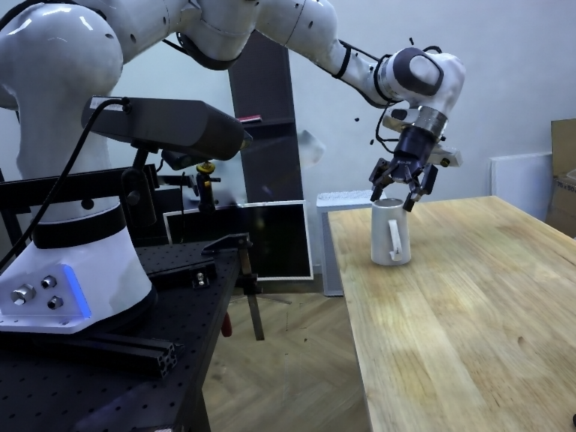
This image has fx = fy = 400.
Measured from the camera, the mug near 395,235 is 31 inches away.
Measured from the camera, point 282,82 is 80 inches away.
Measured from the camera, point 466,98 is 80 inches away.
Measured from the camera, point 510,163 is 81 inches away.
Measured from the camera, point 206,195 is 28 inches away.
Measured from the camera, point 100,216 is 21 inches away.
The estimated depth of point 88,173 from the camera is 12 inches.
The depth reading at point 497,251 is 33 inches.
